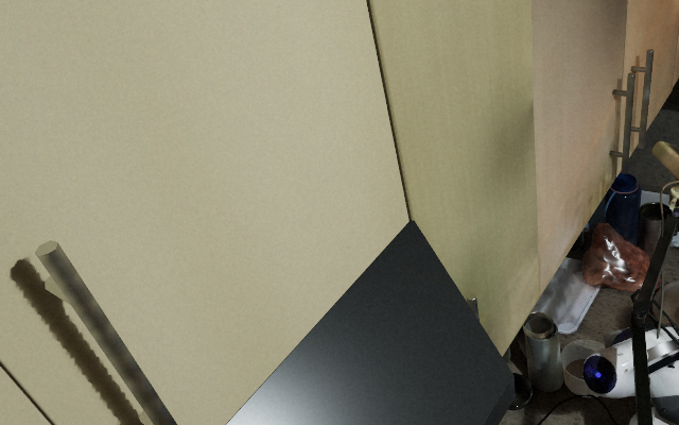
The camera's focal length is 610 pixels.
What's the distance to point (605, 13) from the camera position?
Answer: About 94.9 centimeters.
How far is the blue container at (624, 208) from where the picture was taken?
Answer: About 170.2 centimeters.
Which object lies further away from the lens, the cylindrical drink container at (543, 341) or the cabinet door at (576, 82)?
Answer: The cylindrical drink container.
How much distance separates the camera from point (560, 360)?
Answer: About 149.8 centimeters.
